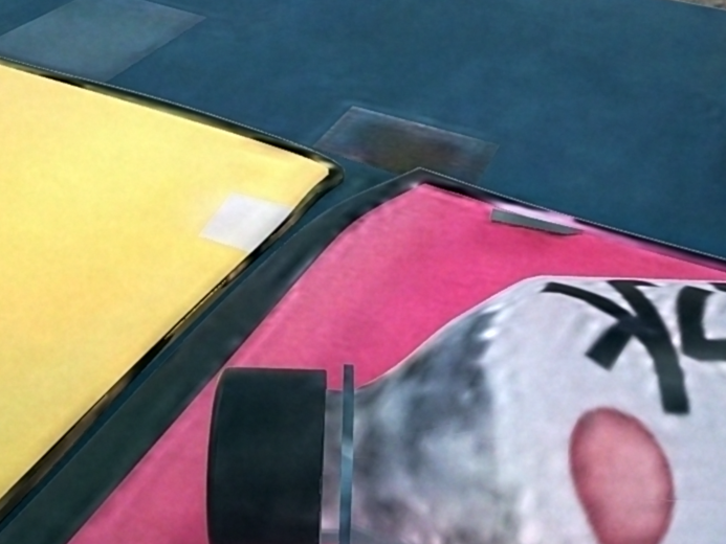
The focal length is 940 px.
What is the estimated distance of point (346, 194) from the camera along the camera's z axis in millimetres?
277

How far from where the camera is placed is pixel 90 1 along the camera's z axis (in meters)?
0.386

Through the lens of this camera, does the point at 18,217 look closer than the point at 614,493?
No

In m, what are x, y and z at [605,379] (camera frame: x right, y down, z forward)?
(0.032, 0.014, 0.124)

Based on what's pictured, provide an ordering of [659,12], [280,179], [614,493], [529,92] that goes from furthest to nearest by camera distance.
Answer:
[659,12]
[529,92]
[280,179]
[614,493]

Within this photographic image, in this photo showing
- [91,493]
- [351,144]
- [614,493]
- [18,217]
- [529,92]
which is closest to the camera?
[614,493]

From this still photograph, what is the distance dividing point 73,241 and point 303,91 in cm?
11.3

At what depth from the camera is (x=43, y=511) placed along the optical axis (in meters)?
0.176

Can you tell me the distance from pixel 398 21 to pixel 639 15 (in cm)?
10.1

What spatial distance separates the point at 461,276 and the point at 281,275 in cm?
4.6

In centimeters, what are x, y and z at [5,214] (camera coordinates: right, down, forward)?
(-9.9, -1.6, 25.6)

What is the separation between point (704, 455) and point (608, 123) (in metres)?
0.216

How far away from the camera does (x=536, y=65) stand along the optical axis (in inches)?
13.91

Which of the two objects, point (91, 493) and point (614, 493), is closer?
point (614, 493)

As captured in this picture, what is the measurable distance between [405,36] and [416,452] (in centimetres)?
26.6

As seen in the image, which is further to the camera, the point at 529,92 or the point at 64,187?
the point at 529,92

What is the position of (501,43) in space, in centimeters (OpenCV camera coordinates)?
(5.3, -8.8, 36.8)

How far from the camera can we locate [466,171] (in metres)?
0.290

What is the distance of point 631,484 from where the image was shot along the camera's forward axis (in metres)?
0.118

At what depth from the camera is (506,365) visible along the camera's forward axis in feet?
0.425

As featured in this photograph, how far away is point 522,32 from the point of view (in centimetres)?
37.7

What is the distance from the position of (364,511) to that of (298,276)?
11.0 cm

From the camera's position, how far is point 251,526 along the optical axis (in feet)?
0.440
